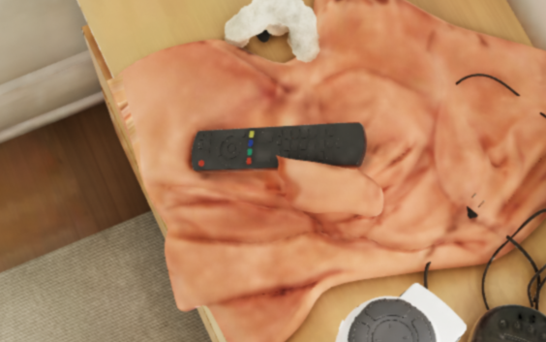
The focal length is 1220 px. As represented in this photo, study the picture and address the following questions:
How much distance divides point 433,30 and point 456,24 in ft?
0.215

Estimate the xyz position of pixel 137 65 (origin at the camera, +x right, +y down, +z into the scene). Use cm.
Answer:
(-16.5, -12.9, 148.7)

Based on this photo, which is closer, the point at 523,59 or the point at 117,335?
the point at 523,59

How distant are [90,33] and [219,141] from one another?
18.11 inches

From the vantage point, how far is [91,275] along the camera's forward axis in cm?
217.3

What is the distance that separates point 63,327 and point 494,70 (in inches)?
39.28

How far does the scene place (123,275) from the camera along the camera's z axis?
2175 millimetres

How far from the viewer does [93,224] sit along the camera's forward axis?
2.212 metres

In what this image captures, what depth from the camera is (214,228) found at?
139.4 centimetres

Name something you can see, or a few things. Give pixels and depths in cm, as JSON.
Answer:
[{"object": "black cord", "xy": [518, 246], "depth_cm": 138.3}]

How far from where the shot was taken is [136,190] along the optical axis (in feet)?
7.336

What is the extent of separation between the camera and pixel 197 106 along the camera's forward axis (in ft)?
4.759

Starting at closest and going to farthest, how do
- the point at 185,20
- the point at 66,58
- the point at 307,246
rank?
the point at 307,246 < the point at 185,20 < the point at 66,58

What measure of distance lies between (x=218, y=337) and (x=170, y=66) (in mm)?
511

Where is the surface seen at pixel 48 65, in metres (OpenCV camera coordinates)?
(-0.391, -0.184, 2.122)

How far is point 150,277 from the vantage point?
85.66 inches

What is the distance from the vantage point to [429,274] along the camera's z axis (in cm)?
141.2
